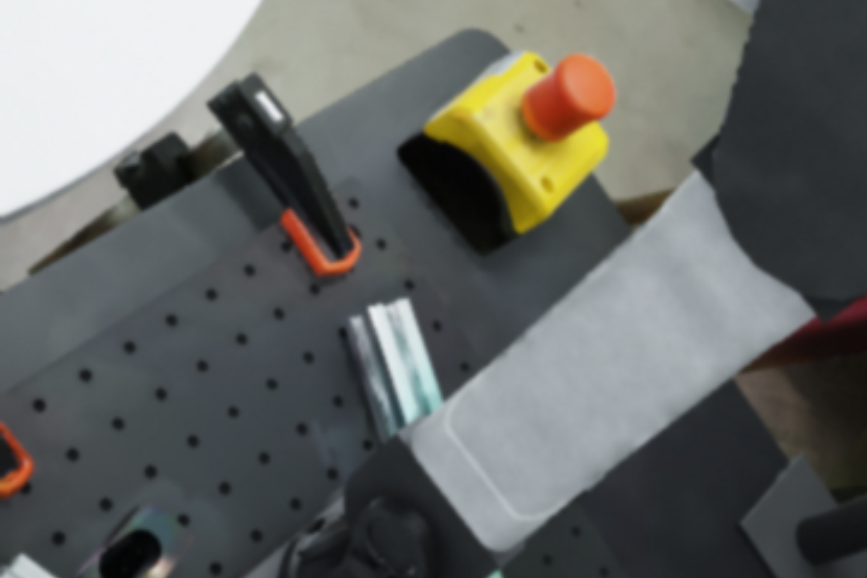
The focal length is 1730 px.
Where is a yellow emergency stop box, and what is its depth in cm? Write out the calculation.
Position in the image: (485, 198)
Edge pixels: (455, 93), (555, 209)
Size in the image = sqrt((555 - 455)^2 + (209 - 93)^2) = 153 px
True size ≈ 8.5 cm
Distance = focal length * true size / size in the image = 1730 * 8.5 / 153 = 96.1 cm
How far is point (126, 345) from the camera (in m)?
0.773
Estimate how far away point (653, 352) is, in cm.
56.1
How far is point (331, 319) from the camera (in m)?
0.847
